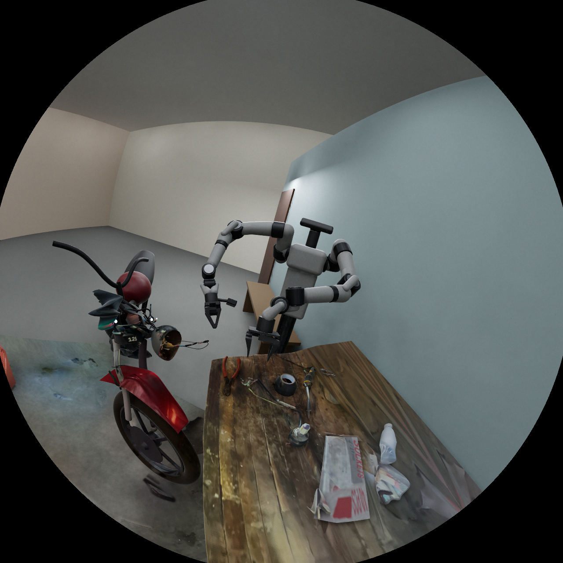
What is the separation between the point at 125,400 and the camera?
0.58 m

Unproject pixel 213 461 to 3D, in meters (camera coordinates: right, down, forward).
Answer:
(-0.164, 0.431, 0.324)

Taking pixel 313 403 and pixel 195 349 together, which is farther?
pixel 195 349

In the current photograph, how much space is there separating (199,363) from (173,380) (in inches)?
13.54

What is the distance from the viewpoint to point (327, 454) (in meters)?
0.40

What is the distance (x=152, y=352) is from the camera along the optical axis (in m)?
1.61

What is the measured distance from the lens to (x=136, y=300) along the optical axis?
98.1cm

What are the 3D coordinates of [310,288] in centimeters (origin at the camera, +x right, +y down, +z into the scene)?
(10.0, 2.4, 69.2)

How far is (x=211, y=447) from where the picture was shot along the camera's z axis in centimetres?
36.0

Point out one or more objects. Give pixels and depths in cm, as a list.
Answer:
- led headlight bulb (301,436): 42.7 cm
- white cardboard socket box (341,466): 35.9 cm
- white plastic bottle (385,451): 38.2 cm
- black tape roll (279,384): 62.1 cm

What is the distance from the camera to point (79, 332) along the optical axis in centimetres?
130.2

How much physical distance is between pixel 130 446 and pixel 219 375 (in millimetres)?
934

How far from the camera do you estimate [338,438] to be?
0.45m

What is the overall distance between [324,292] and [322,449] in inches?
20.53

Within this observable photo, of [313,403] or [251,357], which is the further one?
[251,357]

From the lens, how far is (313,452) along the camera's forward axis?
16.23 inches

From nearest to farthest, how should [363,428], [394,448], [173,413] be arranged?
[394,448] → [363,428] → [173,413]

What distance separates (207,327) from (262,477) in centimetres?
223.0
